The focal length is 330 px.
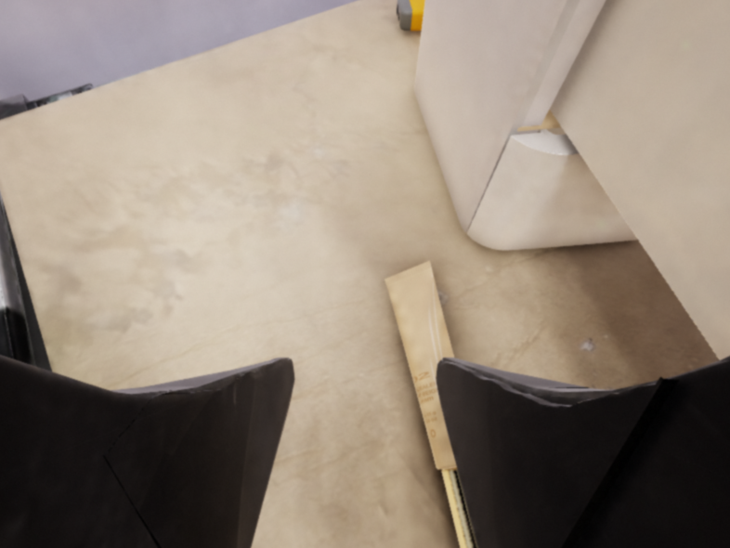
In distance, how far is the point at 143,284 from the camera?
0.19m

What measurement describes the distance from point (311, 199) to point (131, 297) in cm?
12.2

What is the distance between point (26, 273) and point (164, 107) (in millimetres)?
165

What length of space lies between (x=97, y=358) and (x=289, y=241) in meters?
0.12

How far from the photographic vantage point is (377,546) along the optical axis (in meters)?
0.13

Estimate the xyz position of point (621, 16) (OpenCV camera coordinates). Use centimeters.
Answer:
(8.2, -8.2, 9.9)

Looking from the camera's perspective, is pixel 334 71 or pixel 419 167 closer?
pixel 419 167

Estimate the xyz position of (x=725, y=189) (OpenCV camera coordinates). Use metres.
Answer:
(0.090, -0.021, 0.079)

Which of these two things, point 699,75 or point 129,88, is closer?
point 699,75

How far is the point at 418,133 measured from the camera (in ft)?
0.84

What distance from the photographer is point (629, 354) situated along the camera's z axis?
0.556 ft

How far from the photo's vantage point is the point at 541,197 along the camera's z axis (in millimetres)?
158

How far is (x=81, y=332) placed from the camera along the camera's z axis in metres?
0.18

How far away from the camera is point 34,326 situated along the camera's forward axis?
194 mm

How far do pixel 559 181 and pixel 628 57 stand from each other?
0.06 m

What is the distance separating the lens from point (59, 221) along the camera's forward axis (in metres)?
0.22

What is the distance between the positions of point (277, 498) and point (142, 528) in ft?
0.37

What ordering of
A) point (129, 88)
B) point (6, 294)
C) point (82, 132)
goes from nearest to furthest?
point (6, 294)
point (82, 132)
point (129, 88)

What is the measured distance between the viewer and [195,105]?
27.7cm

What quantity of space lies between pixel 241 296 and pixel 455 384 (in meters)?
0.14

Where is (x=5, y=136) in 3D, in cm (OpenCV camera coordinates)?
(-28.3, -11.0, 26.0)

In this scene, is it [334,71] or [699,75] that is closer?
[699,75]

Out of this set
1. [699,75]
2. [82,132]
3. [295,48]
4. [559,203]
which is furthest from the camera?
[295,48]
